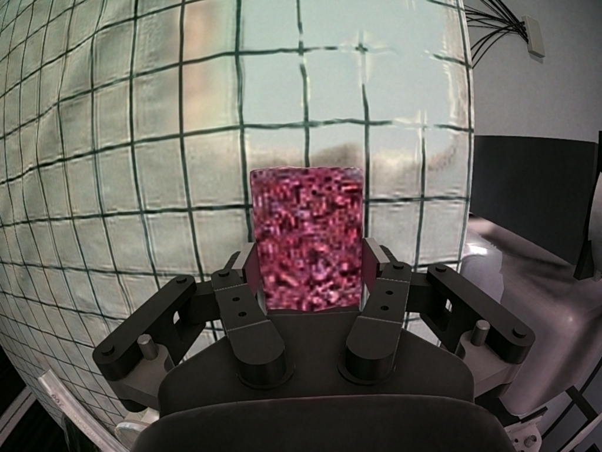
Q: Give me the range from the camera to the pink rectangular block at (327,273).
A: I'd say 6.0 inches.
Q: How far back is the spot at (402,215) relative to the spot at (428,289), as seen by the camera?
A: Depth difference is 2.5 inches.
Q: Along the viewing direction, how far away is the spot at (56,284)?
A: Roughly 7.1 inches from the viewpoint.
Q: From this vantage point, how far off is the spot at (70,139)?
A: Depth: 5.6 inches.
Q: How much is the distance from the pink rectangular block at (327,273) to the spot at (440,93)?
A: The distance is about 5.4 inches.
